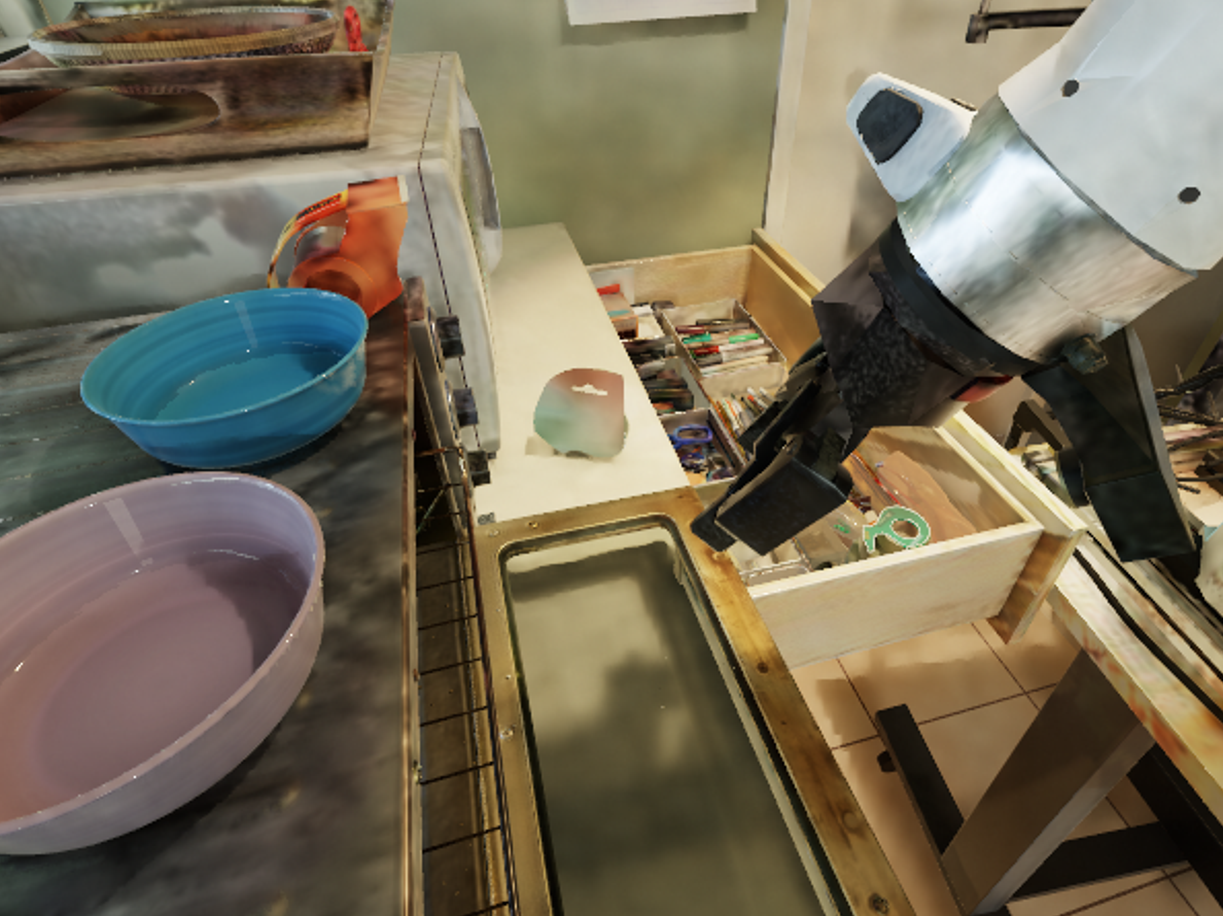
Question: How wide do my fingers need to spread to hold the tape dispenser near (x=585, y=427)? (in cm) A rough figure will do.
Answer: The real width of the tape dispenser near (x=585, y=427) is roughly 9 cm.

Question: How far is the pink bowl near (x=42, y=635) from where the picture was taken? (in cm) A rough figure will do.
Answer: The distance from the camera to the pink bowl near (x=42, y=635) is 21 cm.

